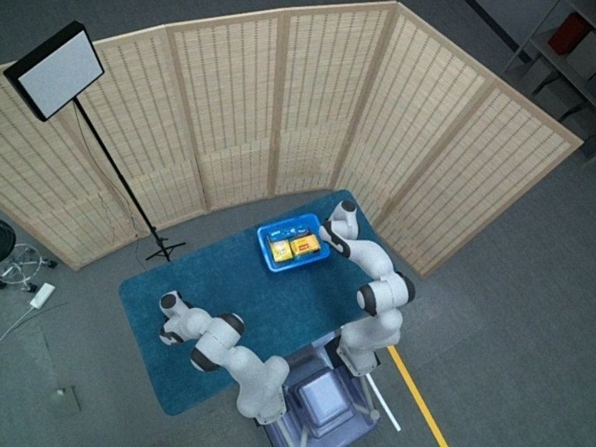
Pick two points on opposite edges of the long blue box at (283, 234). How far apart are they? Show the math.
Physical size ≈ 22.0 cm
Edge pixels: (268, 238), (307, 228)
Size in the image = √((307 − 268)² + (238 − 228)²) = 40 px
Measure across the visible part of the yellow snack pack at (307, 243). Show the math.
Physical size ≈ 15.0 cm
Edge pixels: (292, 249), (318, 240)
Size in the image = √((318 − 292)² + (249 − 240)²) = 28 px
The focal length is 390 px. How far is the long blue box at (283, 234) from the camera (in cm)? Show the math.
Distance = focal length × physical size ÷ size in the image = 390 × 22.0 ÷ 40 = 214.5 cm
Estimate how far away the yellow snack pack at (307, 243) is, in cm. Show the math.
Distance = focal length × physical size ÷ size in the image = 390 × 15.0 ÷ 28 = 208.9 cm
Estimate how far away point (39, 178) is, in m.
1.922
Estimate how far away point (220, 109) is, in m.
2.096
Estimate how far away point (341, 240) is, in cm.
159.7
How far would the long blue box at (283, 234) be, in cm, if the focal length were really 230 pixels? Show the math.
Distance = focal length × physical size ÷ size in the image = 230 × 22.0 ÷ 40 = 126.5 cm
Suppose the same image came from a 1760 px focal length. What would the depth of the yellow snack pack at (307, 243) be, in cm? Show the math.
Distance = focal length × physical size ÷ size in the image = 1760 × 15.0 ÷ 28 = 942.9 cm
